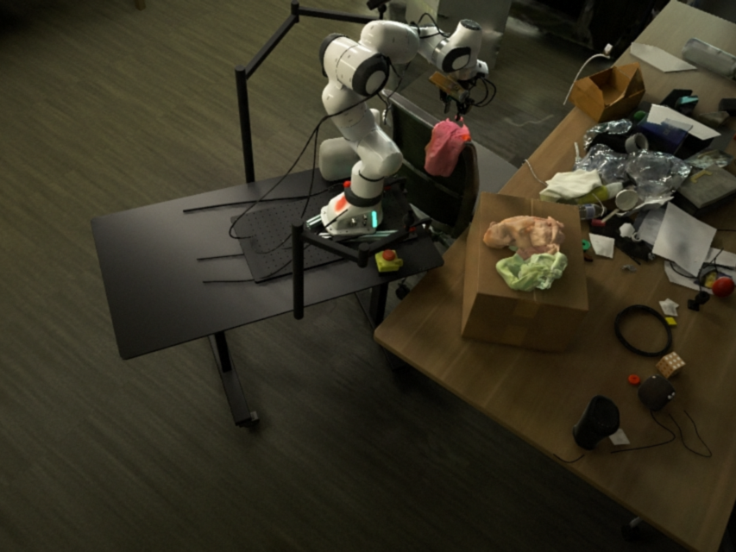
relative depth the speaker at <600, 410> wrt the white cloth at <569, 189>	-0.71 meters
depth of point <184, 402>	2.69 meters
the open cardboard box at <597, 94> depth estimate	2.85 meters
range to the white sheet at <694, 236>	2.49 meters
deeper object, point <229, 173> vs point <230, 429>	point <229, 173>
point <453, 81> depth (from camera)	2.05 meters
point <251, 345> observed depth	2.88 meters
